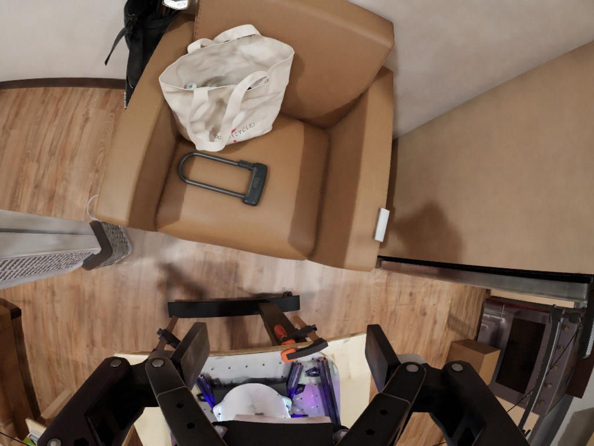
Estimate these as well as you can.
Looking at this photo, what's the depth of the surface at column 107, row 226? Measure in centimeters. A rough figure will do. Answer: About 91 cm.
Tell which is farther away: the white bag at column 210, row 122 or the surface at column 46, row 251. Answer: The farther one is the white bag at column 210, row 122.
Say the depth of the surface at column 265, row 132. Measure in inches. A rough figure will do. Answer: Somewhere near 33 in.
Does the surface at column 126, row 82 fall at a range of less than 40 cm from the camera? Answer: No
